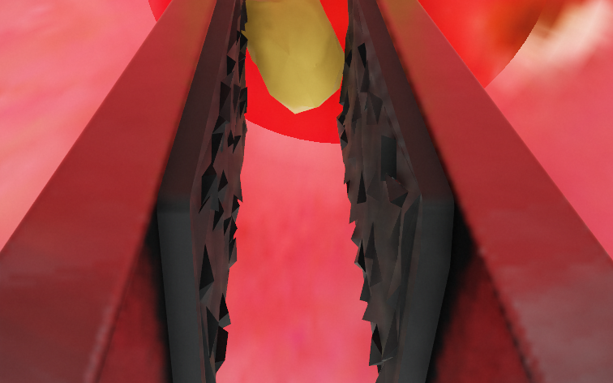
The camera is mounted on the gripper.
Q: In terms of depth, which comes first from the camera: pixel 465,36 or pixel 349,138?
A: pixel 349,138
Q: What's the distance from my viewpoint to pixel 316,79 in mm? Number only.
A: 82
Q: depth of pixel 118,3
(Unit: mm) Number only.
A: 107
